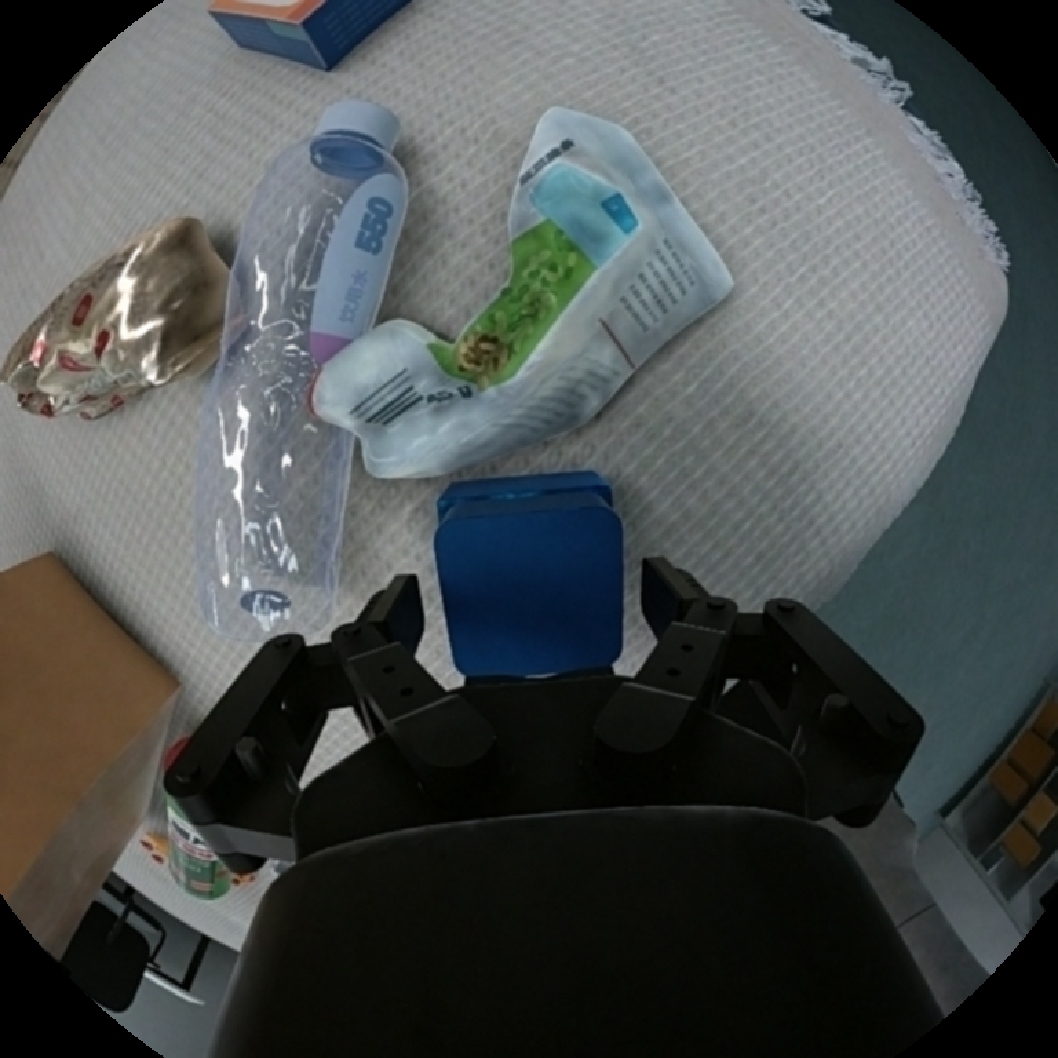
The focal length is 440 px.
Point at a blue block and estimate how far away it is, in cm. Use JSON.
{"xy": [517, 595], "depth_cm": 14.5}
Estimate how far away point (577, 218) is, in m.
0.128
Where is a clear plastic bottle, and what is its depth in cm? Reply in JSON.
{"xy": [298, 266], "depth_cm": 11.2}
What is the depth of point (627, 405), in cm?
18.6
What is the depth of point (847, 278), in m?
0.167
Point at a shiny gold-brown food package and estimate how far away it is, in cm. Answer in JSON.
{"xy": [117, 356], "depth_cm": 12.0}
